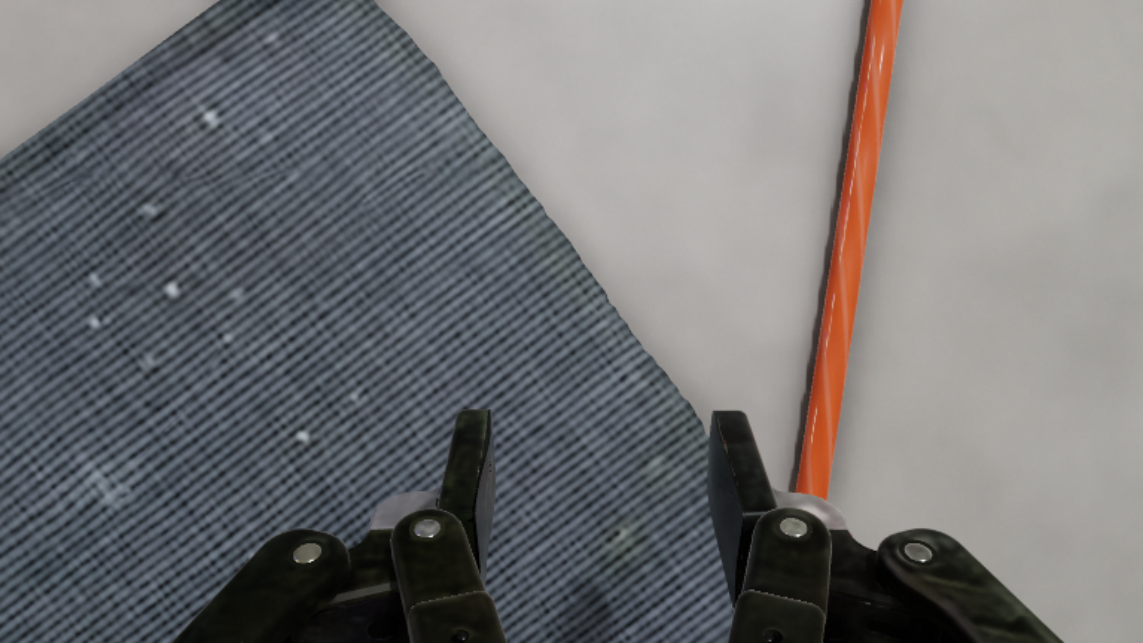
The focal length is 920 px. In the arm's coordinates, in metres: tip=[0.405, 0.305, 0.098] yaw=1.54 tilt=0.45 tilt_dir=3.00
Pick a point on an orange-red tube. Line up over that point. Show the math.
Orange-red tube: pixel (884, 40)
Spot straight below the gripper: (583, 413)
Gap right in the picture ≈ 0.083 m
Gap up in the picture ≈ 0.102 m
Picture right, in the arm's axes = (cos(yaw), sin(yaw)) = (cos(1.54), sin(1.54)) = (0.031, 1.000)
Picture up, in the arm's axes = (-sin(yaw), cos(yaw)) = (-1.000, 0.031)
Move = gap right × picture right + gap up × picture up = 0.083 × (0.031, 1.000) + 0.102 × (-1.000, 0.031) = (-0.099, 0.086) m
New position = tip + move = (0.405, 0.305) + (-0.099, 0.086) = (0.306, 0.391) m
Distance to move = √((-0.099)² + 0.086²) = 0.131 m
Lined up before the move (within 0.02 m)? 0.131 ≥ 0.02, so no
